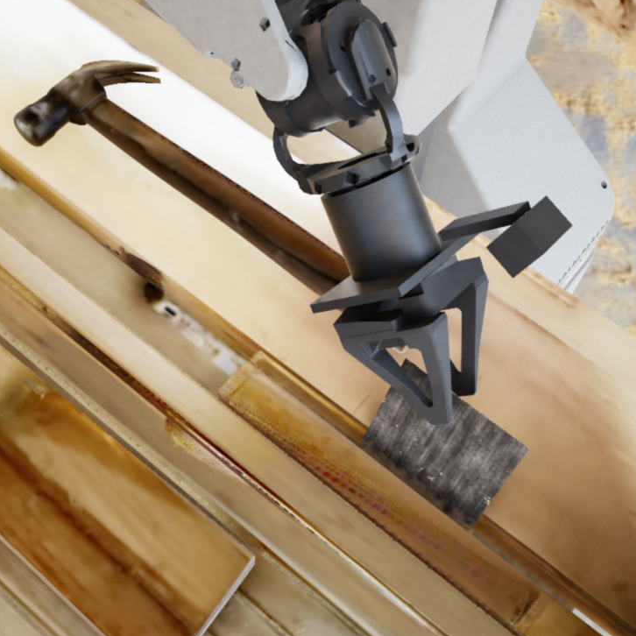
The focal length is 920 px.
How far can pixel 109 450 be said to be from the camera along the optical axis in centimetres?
58.1

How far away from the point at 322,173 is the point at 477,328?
13.6cm

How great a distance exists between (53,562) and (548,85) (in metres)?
1.499

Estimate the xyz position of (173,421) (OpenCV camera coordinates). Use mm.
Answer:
(-97, 70, 620)

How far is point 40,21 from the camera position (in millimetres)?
784

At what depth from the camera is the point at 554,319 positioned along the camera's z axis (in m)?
0.719

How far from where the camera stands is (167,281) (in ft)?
2.244

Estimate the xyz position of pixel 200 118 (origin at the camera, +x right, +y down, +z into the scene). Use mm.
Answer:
(-95, -161, 744)

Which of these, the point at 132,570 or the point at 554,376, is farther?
the point at 554,376

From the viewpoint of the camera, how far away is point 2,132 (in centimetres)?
73.0

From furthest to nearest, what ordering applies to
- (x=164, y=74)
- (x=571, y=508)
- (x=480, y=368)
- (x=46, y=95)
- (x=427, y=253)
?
(x=164, y=74) → (x=46, y=95) → (x=480, y=368) → (x=571, y=508) → (x=427, y=253)

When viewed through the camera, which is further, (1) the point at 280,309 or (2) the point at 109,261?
(2) the point at 109,261

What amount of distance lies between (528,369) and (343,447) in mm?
148

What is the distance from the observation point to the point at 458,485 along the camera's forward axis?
600 millimetres

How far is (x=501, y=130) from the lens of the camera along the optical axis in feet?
3.735

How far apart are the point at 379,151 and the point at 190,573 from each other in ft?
0.900

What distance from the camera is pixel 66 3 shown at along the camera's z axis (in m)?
0.795

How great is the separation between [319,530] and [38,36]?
1.579ft

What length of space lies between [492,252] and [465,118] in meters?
0.661

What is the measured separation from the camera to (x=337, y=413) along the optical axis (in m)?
0.644

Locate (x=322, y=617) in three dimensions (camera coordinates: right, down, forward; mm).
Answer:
(3, 183, 563)

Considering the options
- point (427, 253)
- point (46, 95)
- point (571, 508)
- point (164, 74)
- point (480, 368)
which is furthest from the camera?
point (164, 74)

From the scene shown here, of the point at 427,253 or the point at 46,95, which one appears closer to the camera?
the point at 427,253
